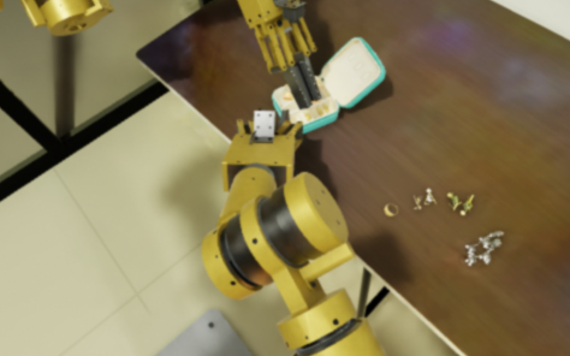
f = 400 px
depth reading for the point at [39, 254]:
1386mm
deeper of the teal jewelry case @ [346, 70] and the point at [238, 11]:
the point at [238, 11]
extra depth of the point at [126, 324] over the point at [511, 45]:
491mm
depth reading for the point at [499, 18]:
816mm
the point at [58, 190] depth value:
1501mm
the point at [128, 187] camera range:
1500mm
